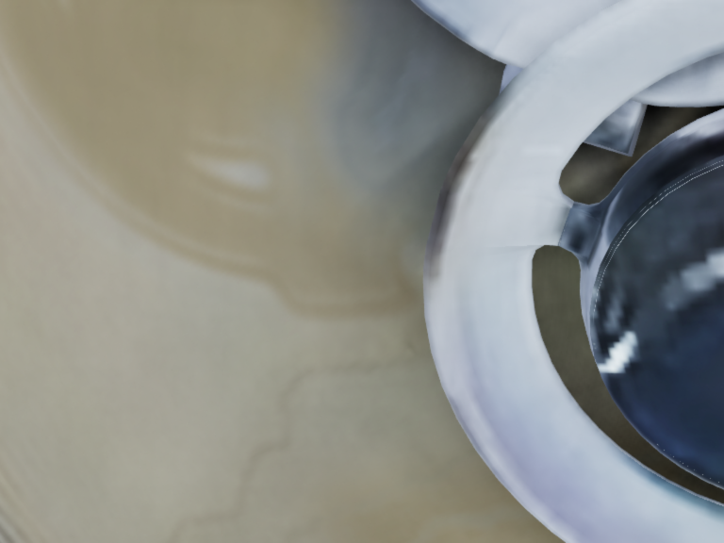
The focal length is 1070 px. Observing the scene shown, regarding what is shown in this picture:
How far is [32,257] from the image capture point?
310mm

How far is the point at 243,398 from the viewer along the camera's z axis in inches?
11.44

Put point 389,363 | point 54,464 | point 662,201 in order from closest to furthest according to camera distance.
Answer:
point 662,201
point 389,363
point 54,464

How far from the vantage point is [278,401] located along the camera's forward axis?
0.285 meters

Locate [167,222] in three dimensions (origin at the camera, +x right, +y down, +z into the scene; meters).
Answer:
(-0.051, -0.013, 0.280)

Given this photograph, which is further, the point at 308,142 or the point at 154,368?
the point at 154,368

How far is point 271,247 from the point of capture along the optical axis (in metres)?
0.267

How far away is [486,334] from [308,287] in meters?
0.066

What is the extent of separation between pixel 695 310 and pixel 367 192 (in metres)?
0.087

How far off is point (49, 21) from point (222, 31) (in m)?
0.054

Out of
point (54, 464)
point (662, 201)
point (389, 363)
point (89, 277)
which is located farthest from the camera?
point (54, 464)

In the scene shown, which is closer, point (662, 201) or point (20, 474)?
point (662, 201)

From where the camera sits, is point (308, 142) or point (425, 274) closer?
point (425, 274)

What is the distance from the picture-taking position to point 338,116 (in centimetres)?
24.3

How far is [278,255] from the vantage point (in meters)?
0.267

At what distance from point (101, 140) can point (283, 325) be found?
0.225ft

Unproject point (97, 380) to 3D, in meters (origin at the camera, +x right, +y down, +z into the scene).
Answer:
(-0.078, 0.032, 0.317)

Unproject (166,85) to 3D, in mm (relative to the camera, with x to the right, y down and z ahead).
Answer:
(-48, -46, 263)

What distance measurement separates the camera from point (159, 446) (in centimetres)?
31.4

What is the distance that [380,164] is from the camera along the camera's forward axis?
24.3 cm

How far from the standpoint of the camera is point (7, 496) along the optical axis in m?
0.361

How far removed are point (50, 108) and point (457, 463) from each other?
14.1cm
